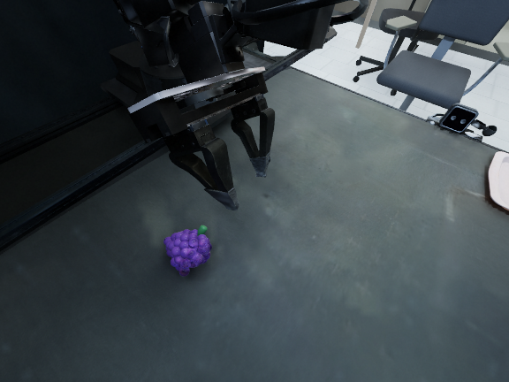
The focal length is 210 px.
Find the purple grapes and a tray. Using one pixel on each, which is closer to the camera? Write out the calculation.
Purple grapes: at (189, 241), depth ≈ 23.8 cm
Tray: at (502, 190), depth ≈ 35.7 cm
Comparison: 23.8 < 35.7
Closer to the camera: purple grapes
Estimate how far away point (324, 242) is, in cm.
29.5
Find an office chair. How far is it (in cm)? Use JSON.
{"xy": [463, 23], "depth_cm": 125.8}
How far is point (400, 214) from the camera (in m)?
0.325
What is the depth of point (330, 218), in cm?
31.6
